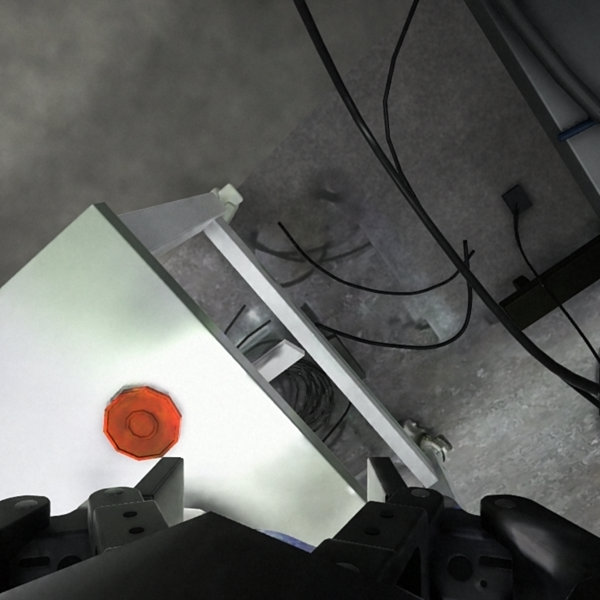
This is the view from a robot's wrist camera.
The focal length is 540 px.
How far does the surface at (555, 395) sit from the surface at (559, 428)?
8.4 cm.
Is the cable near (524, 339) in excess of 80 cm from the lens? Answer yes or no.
No.
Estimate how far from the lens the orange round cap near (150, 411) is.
43.1 cm.
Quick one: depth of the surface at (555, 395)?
122.5 cm.
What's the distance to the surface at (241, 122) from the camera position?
108.9 cm.
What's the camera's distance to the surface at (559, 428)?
124.4 cm.
